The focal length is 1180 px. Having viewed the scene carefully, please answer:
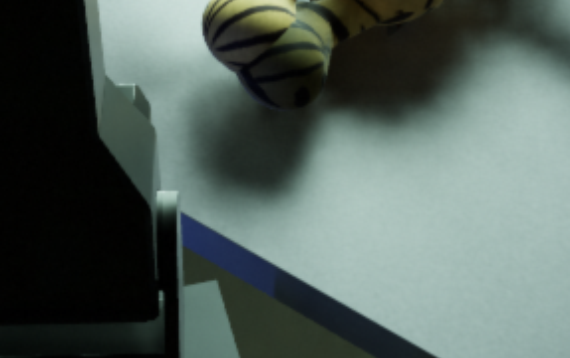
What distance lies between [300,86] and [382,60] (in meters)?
0.083

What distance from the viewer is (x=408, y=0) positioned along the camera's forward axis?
0.605m

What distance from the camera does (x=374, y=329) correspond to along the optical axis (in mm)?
521

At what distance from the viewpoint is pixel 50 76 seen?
1.138 feet

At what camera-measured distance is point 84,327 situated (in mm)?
432

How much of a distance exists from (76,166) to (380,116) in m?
0.267

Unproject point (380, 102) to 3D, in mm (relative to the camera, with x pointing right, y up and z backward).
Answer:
(49, 39, -612)

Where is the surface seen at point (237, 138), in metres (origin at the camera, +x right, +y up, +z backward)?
(-0.024, 0.020, -0.593)

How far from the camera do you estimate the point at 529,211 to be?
0.564 meters

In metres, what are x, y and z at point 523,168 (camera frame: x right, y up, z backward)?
(0.116, 0.005, -0.583)

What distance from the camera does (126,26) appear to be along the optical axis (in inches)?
25.56

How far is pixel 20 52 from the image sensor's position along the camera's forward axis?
341 mm

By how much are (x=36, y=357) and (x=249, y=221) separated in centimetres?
16.9

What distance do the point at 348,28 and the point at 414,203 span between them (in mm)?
101

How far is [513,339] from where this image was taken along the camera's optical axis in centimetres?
51.4

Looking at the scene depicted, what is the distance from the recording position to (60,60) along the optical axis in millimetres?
344
